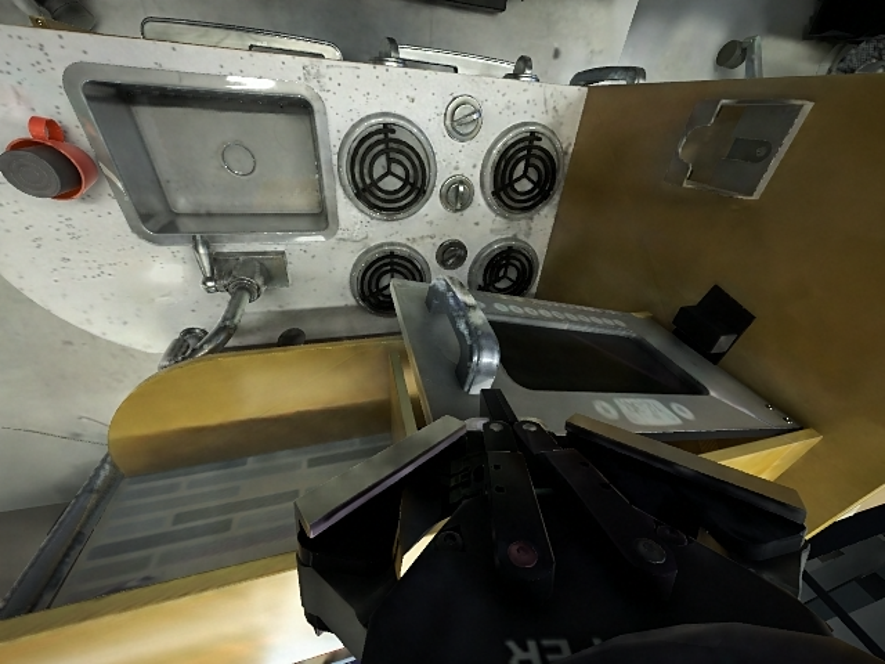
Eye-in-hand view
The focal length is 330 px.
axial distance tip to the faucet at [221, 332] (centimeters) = 19.3
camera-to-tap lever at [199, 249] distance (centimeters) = 41.6
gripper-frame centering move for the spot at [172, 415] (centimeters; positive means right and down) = (-26.4, 6.9)
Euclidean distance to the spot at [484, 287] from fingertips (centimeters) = 43.9
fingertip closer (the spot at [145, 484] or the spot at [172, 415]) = spot at [172, 415]
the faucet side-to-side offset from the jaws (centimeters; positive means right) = -24.8
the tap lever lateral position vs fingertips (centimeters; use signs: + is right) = -32.1
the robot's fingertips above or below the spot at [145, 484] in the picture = above
